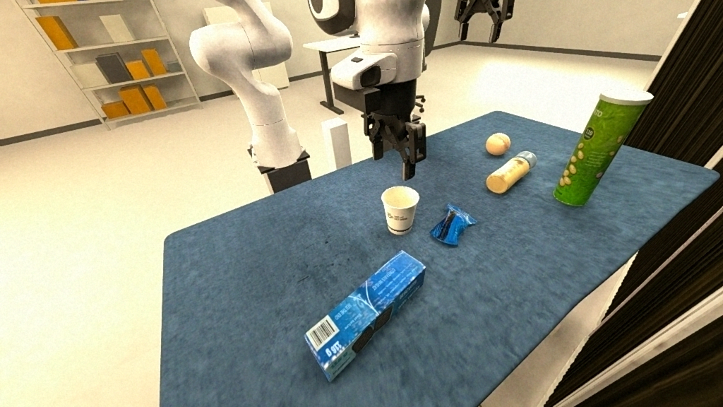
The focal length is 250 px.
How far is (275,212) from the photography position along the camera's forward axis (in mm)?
653

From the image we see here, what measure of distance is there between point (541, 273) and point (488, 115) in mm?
766

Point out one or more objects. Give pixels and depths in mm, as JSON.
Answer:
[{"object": "green can", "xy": [575, 179], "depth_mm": 550}, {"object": "white paper cup", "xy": [402, 219], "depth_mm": 518}, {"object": "cylinder", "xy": [517, 166], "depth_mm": 635}, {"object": "blue cookie box", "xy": [407, 278], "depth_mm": 409}, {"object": "blue wrapped snack packet", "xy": [445, 232], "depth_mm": 528}]

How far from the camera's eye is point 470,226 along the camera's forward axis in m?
0.56

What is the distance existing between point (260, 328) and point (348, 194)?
376mm

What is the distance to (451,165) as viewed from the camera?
29.71 inches

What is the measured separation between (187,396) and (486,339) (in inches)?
17.09

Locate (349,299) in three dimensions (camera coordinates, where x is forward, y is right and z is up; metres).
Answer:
(0.390, -0.019, -0.147)

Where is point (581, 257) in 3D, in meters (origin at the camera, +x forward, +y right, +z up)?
(0.472, 0.410, -0.101)

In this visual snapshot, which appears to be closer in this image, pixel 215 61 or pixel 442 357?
pixel 442 357

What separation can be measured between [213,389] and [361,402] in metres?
0.21

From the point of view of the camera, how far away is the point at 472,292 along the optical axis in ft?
1.43

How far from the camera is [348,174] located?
766 millimetres

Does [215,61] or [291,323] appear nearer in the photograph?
[291,323]

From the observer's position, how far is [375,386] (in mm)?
343

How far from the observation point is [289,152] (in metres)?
0.82

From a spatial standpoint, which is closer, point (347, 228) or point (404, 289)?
point (404, 289)

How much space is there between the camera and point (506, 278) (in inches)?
17.81
